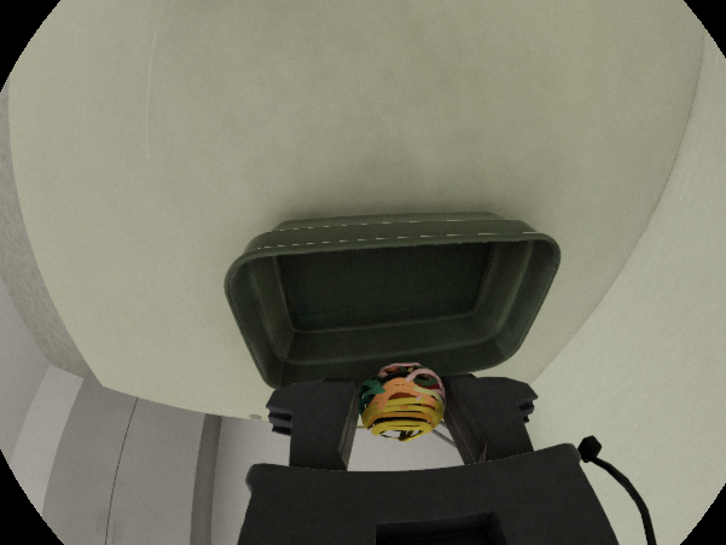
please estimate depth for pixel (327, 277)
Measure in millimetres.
175 millimetres
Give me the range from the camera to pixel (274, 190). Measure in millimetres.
141 millimetres
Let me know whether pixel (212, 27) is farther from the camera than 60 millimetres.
yes
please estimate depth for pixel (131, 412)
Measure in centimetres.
108.3 centimetres
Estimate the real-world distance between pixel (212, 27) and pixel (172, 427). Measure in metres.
1.710 metres
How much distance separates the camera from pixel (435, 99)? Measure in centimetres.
12.1 centimetres
